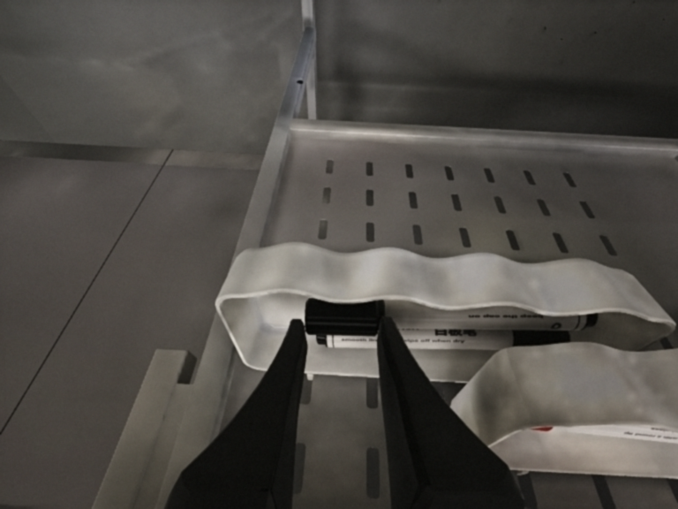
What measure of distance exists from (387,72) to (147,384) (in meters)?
0.679

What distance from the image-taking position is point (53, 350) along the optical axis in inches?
19.69

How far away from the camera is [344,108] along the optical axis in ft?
2.303

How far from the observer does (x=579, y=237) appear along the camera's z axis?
10.19 inches

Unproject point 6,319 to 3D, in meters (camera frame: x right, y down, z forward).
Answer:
(-0.576, 0.112, 0.529)

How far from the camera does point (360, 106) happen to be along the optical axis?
2.286 ft

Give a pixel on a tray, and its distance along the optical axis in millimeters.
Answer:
(260,327), 194 millimeters

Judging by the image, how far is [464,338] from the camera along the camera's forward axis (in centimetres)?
17.2

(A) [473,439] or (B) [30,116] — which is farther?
(B) [30,116]

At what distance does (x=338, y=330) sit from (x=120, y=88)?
0.853 metres

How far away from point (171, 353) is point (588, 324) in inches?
9.02

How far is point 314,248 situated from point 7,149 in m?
1.111

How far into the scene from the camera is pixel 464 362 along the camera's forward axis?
0.622 feet

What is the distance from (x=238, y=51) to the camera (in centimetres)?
61.8

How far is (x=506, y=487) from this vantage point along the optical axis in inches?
2.60

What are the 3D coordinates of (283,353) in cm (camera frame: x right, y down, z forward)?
(-2.0, 3.6, 11.0)

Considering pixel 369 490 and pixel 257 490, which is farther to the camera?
pixel 369 490

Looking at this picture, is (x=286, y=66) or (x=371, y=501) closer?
(x=371, y=501)
